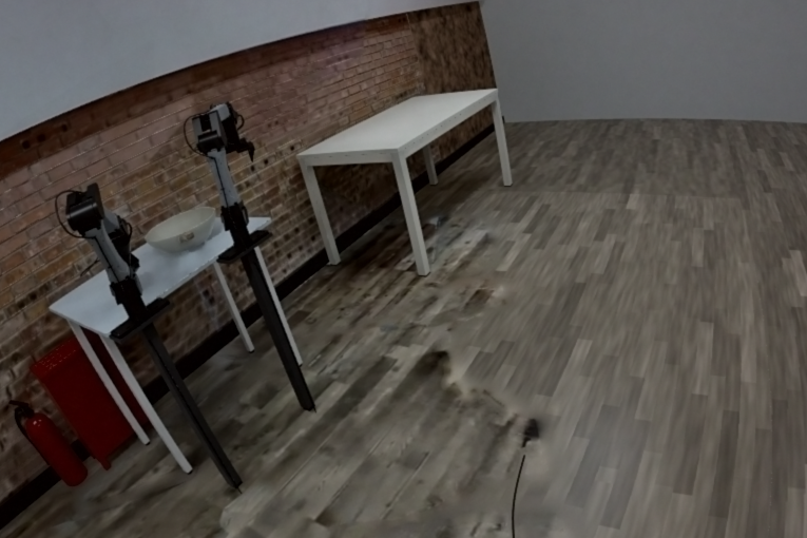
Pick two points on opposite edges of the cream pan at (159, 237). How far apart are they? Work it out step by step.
Real span ≈ 27.8 cm
Edges: (150, 245), (215, 218)
Span in the image = √((215 − 150)² + (245 − 218)²) = 70 px
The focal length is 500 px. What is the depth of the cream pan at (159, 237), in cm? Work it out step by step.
Depth = focal length × real span ÷ span in the image = 500 × 27.8 ÷ 70 = 198.6 cm
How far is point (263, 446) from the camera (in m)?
1.854
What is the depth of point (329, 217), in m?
3.220
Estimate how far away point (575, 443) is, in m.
1.464
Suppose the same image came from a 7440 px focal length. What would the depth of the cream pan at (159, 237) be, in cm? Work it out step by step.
Depth = focal length × real span ÷ span in the image = 7440 × 27.8 ÷ 70 = 2954.7 cm
